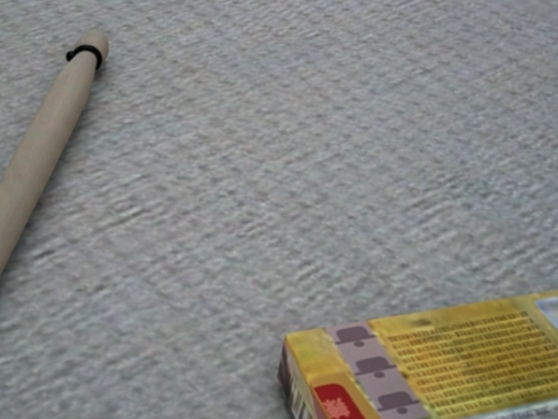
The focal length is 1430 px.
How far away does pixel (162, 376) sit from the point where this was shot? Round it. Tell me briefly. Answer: From the viewpoint of this photo, pixel (162, 376) is 0.45m away.
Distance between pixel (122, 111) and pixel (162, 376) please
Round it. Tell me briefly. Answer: Taking depth into account, pixel (122, 111) and pixel (162, 376) are 0.15m apart.
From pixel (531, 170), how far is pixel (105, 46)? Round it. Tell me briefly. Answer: Straight-line distance, pixel (531, 170) to pixel (105, 46): 0.18m.
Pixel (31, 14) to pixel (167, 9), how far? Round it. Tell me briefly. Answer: The Euclidean distance from pixel (31, 14) to pixel (167, 9) measures 0.06m.
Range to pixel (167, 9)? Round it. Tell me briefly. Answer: The picture puts pixel (167, 9) at a depth of 0.63m.
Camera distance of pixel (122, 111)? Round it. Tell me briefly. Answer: From the viewpoint of this photo, pixel (122, 111) is 0.56m away.
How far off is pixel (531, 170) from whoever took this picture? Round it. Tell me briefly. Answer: The distance between the lens and pixel (531, 170) is 0.58m.
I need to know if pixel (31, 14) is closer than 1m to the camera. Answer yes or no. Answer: yes
